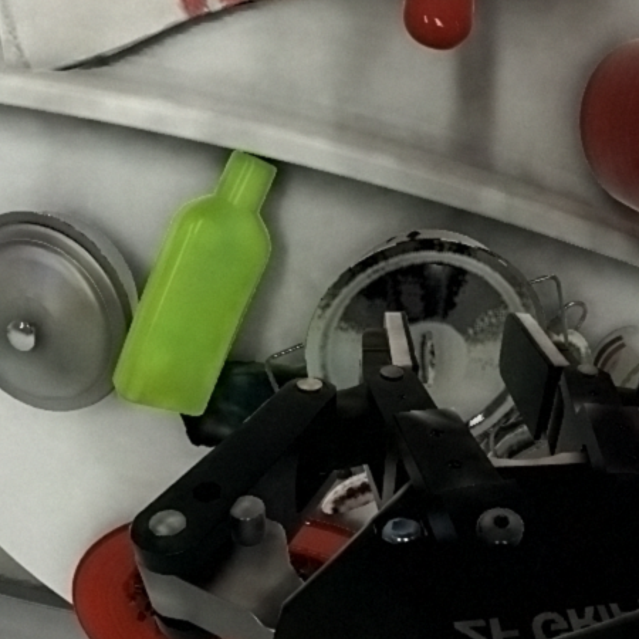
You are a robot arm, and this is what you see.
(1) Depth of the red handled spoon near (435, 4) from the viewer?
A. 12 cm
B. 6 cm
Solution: A. 12 cm
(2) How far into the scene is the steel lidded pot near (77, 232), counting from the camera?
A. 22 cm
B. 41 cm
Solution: A. 22 cm
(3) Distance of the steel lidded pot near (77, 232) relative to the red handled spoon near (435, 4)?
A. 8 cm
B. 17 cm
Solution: B. 17 cm
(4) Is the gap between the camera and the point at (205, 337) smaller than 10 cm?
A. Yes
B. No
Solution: B. No
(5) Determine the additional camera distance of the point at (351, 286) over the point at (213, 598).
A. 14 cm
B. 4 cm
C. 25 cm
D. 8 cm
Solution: A. 14 cm
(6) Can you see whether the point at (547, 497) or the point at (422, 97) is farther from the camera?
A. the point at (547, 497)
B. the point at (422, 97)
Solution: B. the point at (422, 97)
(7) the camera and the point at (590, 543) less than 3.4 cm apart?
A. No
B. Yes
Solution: A. No
